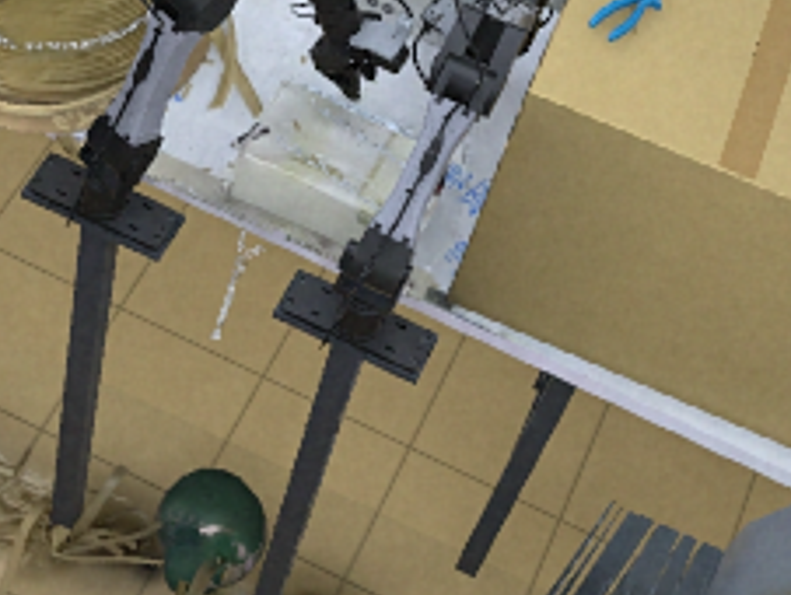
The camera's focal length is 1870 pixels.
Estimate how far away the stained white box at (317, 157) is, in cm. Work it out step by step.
Physical size ~ 18.2 cm
Edge pixels: (288, 219), (342, 105)
Size in the image = sqrt((342 - 288)**2 + (219 - 105)**2) = 126 px
Distance = focal length * physical size / size in the image = 1870 * 18.2 / 126 = 270.1 cm
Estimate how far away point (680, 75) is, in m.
2.309
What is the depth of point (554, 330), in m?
2.591
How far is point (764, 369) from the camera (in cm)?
247.5
